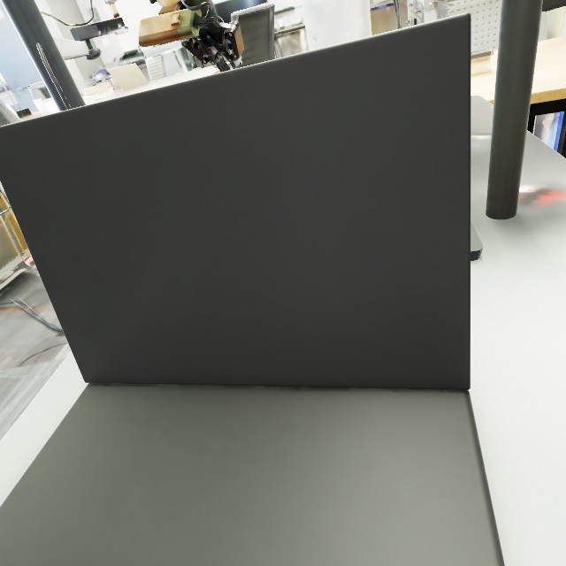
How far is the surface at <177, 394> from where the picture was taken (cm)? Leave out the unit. 33.8
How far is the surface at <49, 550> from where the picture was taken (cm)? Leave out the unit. 25.5
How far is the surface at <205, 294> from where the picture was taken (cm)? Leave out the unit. 30.0
